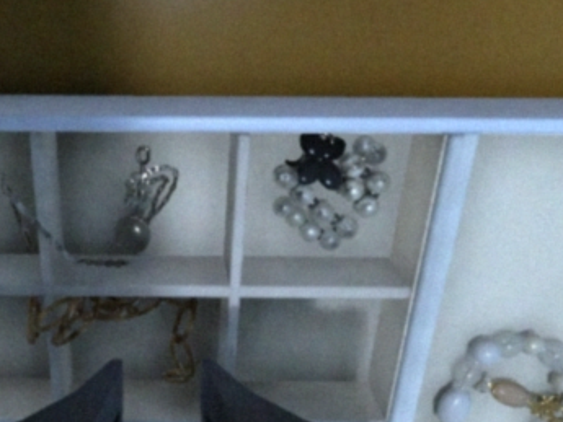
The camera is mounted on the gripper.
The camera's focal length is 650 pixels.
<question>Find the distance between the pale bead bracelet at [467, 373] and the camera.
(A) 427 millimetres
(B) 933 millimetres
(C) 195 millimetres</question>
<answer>(C) 195 millimetres</answer>
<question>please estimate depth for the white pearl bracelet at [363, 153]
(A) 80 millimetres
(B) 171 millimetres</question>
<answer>(B) 171 millimetres</answer>
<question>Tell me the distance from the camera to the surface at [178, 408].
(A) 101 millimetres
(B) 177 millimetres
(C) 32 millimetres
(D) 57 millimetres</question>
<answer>(B) 177 millimetres</answer>
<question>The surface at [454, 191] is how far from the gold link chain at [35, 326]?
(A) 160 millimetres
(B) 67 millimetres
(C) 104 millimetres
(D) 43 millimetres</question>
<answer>(C) 104 millimetres</answer>
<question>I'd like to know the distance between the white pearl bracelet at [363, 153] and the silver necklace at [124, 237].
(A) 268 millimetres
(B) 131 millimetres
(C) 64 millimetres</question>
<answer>(C) 64 millimetres</answer>
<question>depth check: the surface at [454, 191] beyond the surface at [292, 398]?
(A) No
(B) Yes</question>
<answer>(A) No</answer>
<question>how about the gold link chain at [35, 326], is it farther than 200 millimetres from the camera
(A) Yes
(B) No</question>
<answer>(B) No</answer>
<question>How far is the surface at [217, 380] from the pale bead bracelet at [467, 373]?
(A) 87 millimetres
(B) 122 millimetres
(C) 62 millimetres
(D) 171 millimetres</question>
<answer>(A) 87 millimetres</answer>
